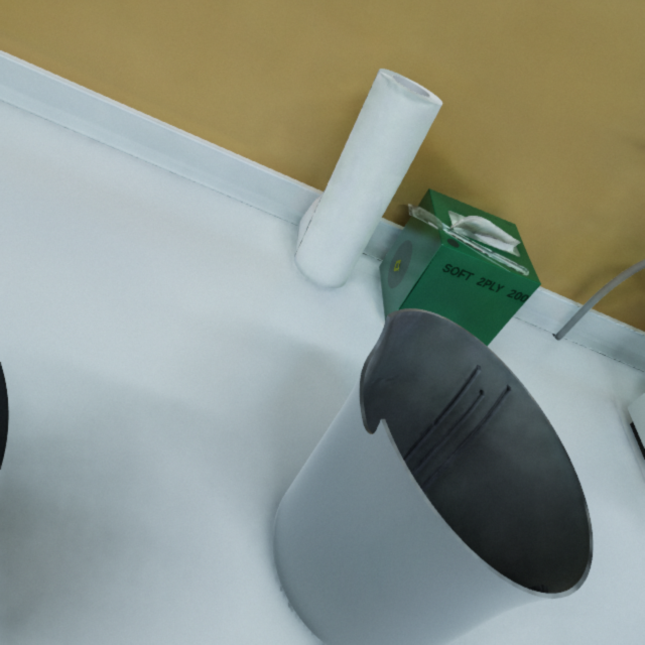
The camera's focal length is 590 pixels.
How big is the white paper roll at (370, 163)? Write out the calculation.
Physical size ≈ 21.9 cm
Opposite edges: (309, 281), (413, 81)
Size in the image = sqrt((413 - 309)^2 + (281 - 81)^2) = 225 px
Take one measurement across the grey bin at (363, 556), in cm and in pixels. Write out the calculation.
Physical size ≈ 19.9 cm
Opposite edges: (272, 539), (551, 424)
Size in the image = sqrt((551 - 272)^2 + (539 - 424)^2) = 302 px
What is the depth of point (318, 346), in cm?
56.1
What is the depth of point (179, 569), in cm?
36.0
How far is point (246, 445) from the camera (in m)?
0.445
